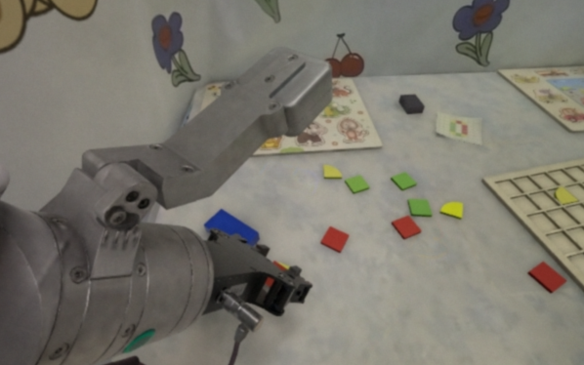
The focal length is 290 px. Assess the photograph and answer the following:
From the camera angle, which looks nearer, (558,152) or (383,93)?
(558,152)

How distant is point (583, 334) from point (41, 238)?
414 mm

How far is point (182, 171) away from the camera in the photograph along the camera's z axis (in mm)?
115

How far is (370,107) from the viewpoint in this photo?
0.53 metres

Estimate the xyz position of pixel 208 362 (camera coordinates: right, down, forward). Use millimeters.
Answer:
(-74, 160, 260)

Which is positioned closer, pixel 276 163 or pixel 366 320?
pixel 366 320

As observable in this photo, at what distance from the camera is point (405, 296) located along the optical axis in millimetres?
295

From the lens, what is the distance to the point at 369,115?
1.690ft

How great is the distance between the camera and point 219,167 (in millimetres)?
128

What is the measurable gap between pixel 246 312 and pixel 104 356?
0.229ft

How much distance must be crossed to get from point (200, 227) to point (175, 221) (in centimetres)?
3.6

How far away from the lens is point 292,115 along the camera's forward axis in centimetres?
14.5

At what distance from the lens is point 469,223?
0.35 metres

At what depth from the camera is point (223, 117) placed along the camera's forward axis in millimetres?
137

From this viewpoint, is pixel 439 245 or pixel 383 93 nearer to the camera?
pixel 439 245

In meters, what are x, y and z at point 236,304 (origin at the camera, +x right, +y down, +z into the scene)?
(-0.031, 0.069, 0.164)

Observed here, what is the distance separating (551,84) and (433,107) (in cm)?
27.7
